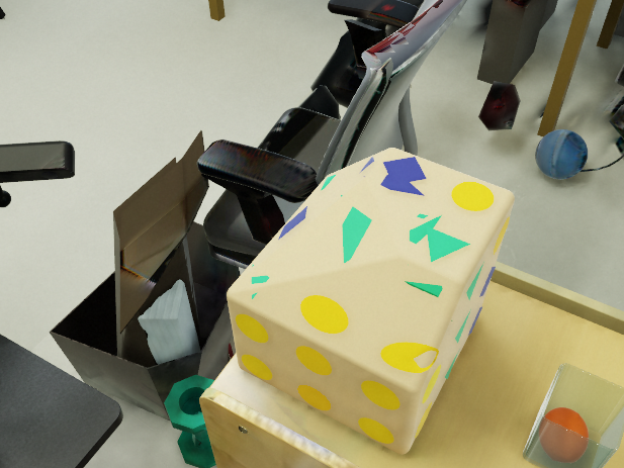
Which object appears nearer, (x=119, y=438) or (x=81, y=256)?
(x=119, y=438)

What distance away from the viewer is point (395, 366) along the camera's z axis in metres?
0.508

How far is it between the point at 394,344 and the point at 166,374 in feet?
3.707

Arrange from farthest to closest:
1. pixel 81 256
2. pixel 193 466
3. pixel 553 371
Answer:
pixel 81 256, pixel 193 466, pixel 553 371

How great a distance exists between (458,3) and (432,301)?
74.4 centimetres

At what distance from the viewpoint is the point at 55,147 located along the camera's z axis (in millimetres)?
780

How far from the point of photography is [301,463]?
59.6cm

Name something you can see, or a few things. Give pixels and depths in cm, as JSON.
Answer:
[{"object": "large beige box", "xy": [349, 311], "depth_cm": 52.4}, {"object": "glass", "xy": [580, 386], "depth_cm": 57.3}, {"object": "packing paper", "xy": [172, 333], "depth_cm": 145.6}]

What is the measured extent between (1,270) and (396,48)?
1540mm

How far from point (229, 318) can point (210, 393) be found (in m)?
1.068

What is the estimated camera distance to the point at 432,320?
1.639 ft

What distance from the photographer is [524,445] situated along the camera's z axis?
0.596 m

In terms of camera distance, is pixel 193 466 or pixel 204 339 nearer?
pixel 193 466

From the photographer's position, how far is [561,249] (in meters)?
2.072

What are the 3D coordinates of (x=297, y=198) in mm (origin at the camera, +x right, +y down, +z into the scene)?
(-24, -61, 1167)

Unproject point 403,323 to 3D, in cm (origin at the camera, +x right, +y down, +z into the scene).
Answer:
(6.8, 6.8, 50.8)

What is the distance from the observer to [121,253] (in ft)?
4.480

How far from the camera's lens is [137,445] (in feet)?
5.454
